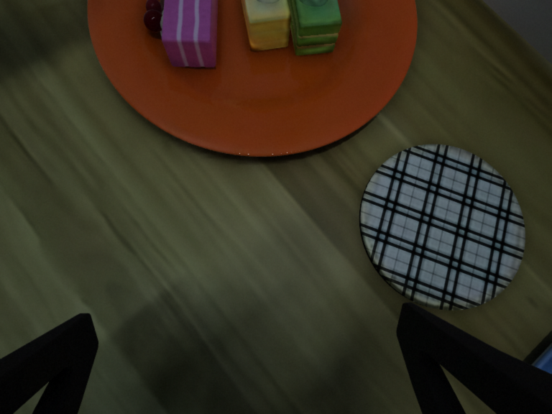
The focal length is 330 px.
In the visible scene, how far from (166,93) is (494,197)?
22.6 centimetres

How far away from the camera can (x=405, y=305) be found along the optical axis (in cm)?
10.7

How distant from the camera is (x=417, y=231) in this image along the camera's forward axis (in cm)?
21.1

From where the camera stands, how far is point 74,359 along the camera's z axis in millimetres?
92

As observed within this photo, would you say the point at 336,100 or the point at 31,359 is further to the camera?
the point at 336,100

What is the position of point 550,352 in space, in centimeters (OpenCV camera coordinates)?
(16.0, 8.4, 19.1)

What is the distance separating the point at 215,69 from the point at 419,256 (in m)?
0.184

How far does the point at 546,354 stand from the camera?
0.626ft

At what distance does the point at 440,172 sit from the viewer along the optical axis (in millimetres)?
221

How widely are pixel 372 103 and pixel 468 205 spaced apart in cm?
9.2

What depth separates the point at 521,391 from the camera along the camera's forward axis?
0.063m

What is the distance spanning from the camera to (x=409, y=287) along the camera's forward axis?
0.668 feet

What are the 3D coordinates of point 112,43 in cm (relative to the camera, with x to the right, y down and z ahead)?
(-10.7, -10.7, 21.5)

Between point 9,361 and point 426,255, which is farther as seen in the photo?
point 426,255

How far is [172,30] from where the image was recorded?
0.659 feet

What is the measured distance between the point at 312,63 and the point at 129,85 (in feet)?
0.406
